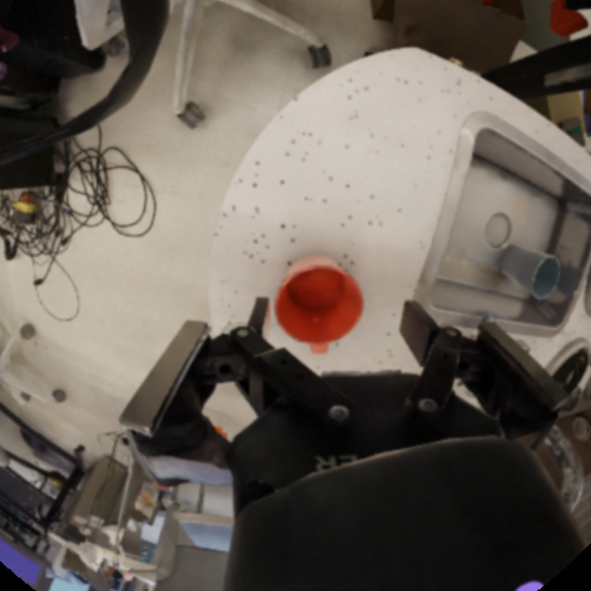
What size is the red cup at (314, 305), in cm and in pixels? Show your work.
Physical size ≈ 5.8 cm
Edges: (286, 333), (347, 273)
Apparent size = √((347 − 286)² + (333 − 273)²) = 86 px
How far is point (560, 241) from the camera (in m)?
0.252
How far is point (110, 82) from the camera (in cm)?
64.9
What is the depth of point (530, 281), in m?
0.222
